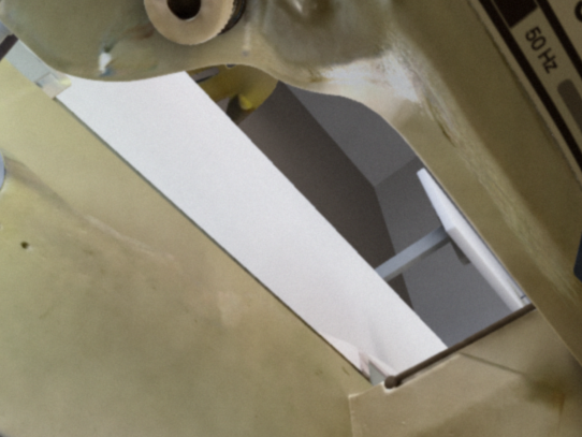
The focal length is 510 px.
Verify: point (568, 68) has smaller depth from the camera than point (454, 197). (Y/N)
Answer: Y.
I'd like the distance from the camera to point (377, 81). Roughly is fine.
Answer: 6 inches.
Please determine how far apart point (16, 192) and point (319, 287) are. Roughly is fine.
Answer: 10 inches.
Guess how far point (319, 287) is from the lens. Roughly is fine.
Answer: 17 inches.
